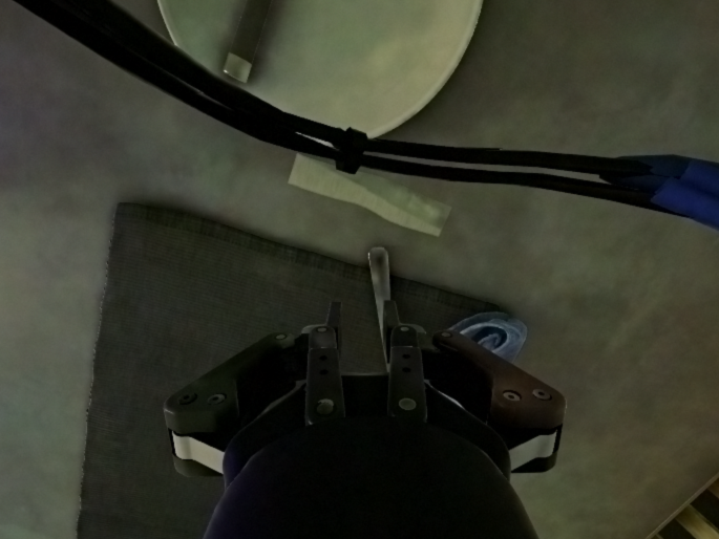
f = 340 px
depth of the silver fork at pixel column 383, row 294 ... 28.1 centimeters
straight-line distance point column 299, row 244 to the silver fork at pixel column 383, row 294 ... 8.0 centimeters
camera-to-point column 50, row 283 distance ... 28.8 centimeters
more remote of point column 498, row 476 and point column 69, row 216 ... point column 69, row 216
point column 201, row 367 distance from viewpoint ... 31.3 centimeters
